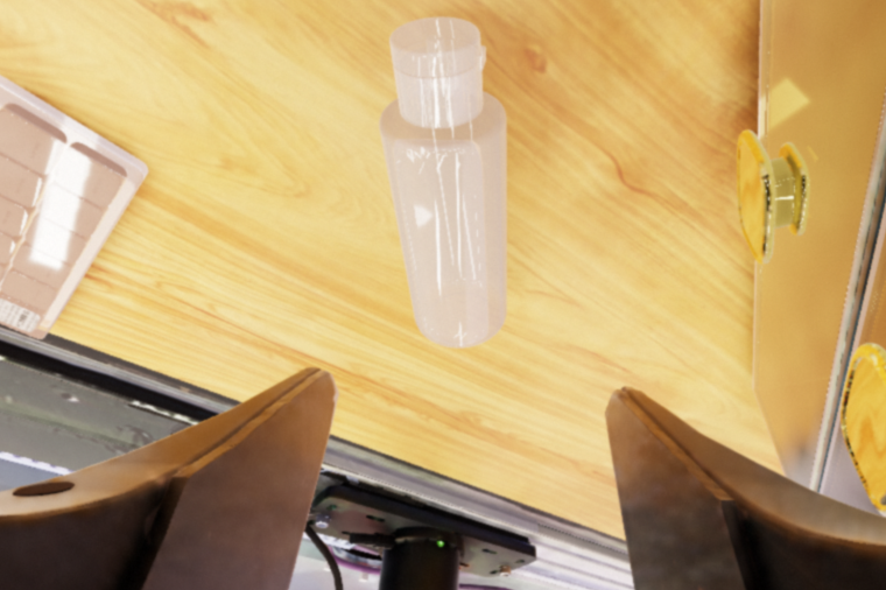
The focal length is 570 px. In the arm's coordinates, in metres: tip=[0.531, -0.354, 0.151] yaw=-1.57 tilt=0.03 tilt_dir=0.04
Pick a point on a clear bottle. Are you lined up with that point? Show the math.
Clear bottle: at (427, 188)
Going straight down, the gripper lands at: (472, 214)
Offset right in the picture ≈ -0.014 m
Offset up in the picture ≈ 0.011 m
Picture right, in the arm's axes = (cos(yaw), sin(yaw)) = (cos(-1.57), sin(-1.57)) = (0.001, -1.000)
Picture up, in the arm's axes = (-sin(yaw), cos(yaw)) = (1.000, 0.001)
Move = offset right × picture right + offset up × picture up = -0.014 × (0.001, -1.000) + 0.011 × (1.000, 0.001) = (0.011, 0.014) m
New position = tip + move = (0.531, -0.354) + (0.011, 0.014) = (0.542, -0.340) m
Length of the move = √(0.011² + 0.014²) = 0.018 m
Lined up (within 0.02 m)? 0.018 < 0.02, so yes
